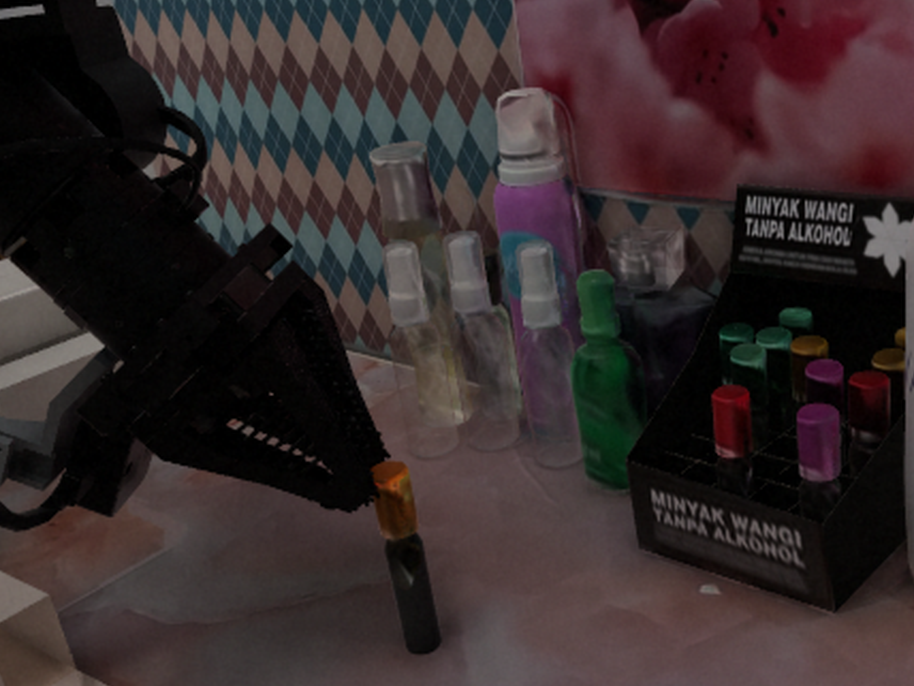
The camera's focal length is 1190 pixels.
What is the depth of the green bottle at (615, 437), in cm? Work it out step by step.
Real size ≈ 8.1 cm
Endpoints: (601, 339), (624, 491)
Size in pixels = sqrt((624 - 601)^2 + (491 - 339)^2) = 154 px
Distance from the camera = focal length * real size / size in pixels = 1190 * 8.1 / 154 = 62.6 cm
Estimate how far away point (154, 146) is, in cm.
40.7
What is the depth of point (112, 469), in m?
0.47
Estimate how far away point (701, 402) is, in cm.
58.2
